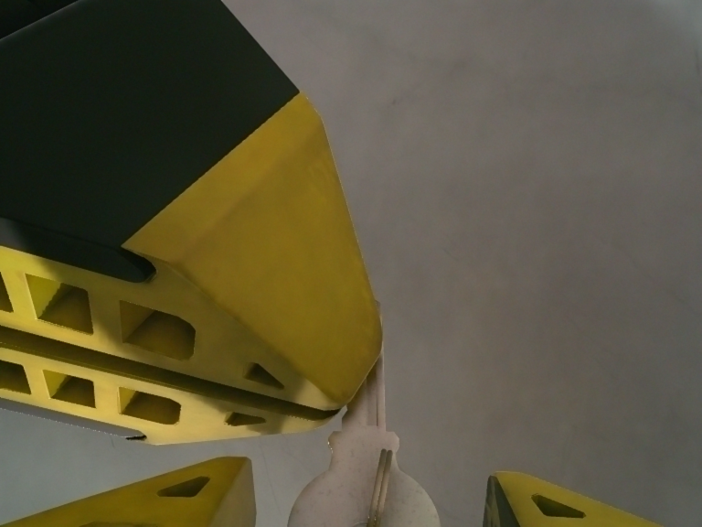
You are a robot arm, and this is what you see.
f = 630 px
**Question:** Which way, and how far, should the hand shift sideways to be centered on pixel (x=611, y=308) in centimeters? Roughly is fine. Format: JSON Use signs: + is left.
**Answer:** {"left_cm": -9}

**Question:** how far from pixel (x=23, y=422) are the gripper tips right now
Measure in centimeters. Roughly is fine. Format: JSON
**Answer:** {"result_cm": 28}

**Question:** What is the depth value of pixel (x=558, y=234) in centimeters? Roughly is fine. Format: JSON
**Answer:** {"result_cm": 25}

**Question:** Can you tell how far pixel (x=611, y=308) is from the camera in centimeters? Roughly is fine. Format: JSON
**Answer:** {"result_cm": 24}

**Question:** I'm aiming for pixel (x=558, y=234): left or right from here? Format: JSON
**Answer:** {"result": "right"}

